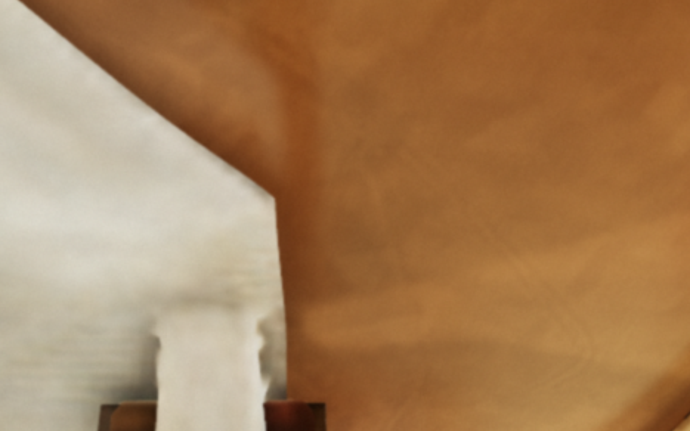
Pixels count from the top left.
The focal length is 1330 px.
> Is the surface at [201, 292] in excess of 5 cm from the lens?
yes
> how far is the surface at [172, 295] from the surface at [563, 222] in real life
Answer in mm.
I get 36 mm.
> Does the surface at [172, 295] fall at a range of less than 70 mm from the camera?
no
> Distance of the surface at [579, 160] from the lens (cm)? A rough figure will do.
I'd estimate 11 cm.
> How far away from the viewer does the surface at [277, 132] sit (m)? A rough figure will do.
0.11 m from the camera.
